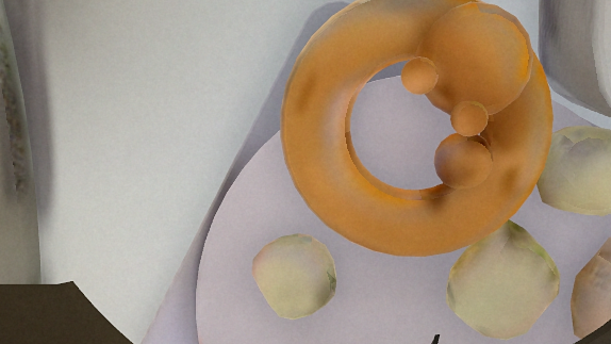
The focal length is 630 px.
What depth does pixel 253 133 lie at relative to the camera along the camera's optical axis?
0.170m

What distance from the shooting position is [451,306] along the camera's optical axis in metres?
0.155

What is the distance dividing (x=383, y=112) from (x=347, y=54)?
0.024m

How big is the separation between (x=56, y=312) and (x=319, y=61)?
0.126 m

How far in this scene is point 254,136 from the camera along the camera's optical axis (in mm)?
170

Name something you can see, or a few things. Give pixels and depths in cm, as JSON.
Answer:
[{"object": "orange ring", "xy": [488, 179], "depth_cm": 14.3}]

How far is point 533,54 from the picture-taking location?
140 millimetres

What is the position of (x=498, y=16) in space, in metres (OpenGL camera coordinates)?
(0.040, 0.032, -0.131)

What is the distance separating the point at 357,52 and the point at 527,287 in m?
0.067

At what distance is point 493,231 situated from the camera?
147mm

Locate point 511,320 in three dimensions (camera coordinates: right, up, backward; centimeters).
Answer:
(4.9, -3.5, -15.0)

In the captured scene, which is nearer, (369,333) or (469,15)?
(469,15)

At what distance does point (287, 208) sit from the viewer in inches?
6.34

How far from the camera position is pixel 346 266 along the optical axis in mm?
163

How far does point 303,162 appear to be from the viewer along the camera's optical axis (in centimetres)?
14.2

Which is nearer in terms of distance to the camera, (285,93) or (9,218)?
(285,93)

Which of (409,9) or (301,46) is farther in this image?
(301,46)
